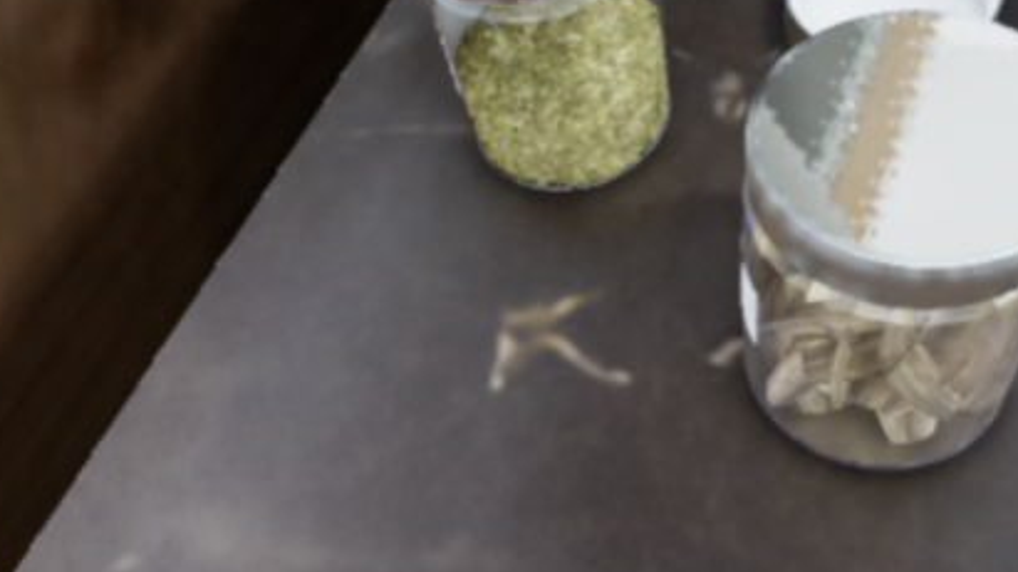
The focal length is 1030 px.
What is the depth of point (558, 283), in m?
0.37
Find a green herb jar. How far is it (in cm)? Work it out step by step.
Position in the image: (590, 80)
Endpoints: (455, 86), (665, 38)
Apparent size = √((665 − 455)² + (86 − 38)²) = 215 px
Actual size ≈ 7.6 cm
Distance from the camera = focal length × actual size / apparent size = 1030 × 7.6 / 215 = 36.4 cm
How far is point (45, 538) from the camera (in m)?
0.36
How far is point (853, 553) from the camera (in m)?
0.30
